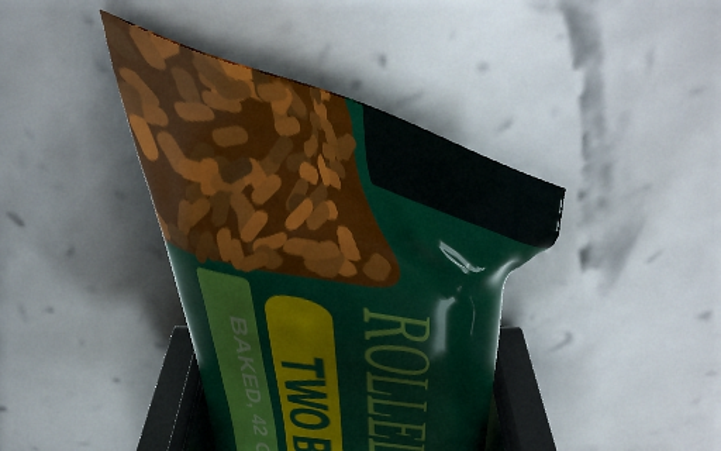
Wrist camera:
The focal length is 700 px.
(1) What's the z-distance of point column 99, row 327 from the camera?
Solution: 12.1 cm
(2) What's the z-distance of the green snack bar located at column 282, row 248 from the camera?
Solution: 8.3 cm
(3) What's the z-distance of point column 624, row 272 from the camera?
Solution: 11.3 cm
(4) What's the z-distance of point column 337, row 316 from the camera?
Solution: 8.8 cm
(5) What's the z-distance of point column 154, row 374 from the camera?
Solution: 12.7 cm
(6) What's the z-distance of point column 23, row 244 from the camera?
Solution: 11.0 cm
